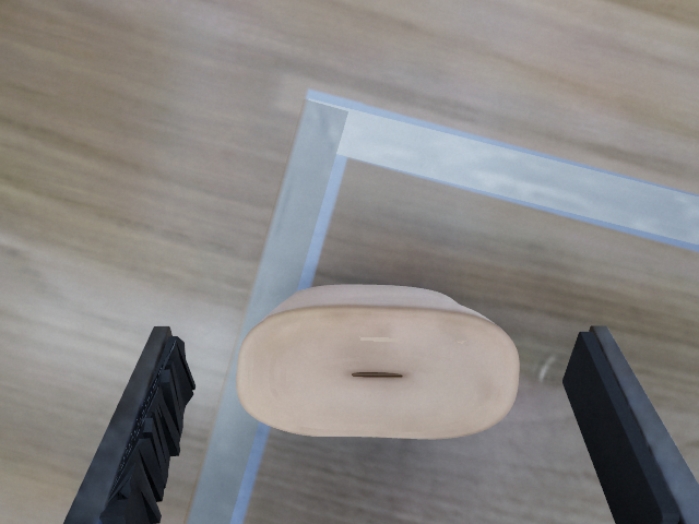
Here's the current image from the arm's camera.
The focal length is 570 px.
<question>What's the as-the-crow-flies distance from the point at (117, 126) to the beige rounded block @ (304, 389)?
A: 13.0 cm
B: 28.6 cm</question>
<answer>A</answer>
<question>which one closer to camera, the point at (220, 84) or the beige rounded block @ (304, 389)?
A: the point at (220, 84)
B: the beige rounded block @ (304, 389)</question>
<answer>B</answer>
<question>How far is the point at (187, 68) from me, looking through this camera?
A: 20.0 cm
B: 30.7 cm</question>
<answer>A</answer>
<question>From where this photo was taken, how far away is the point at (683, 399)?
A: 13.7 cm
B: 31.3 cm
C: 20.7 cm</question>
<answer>C</answer>
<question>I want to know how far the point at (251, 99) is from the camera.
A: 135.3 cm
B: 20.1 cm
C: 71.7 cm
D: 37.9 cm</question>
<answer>B</answer>
